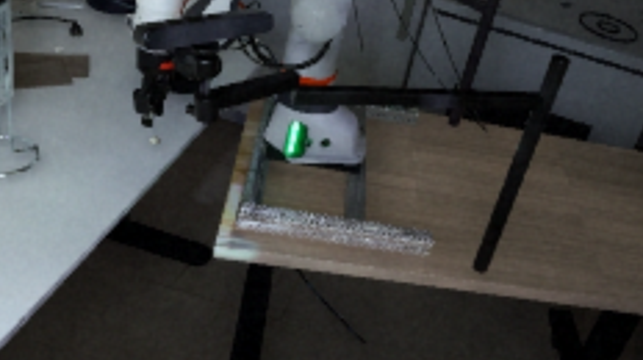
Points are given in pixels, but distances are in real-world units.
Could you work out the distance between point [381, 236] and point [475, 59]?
0.58 m
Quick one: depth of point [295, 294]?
2.38 m
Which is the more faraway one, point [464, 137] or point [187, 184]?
point [187, 184]
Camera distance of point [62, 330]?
2.15 m
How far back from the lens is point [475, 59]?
1.77 m
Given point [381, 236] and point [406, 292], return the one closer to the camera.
point [381, 236]
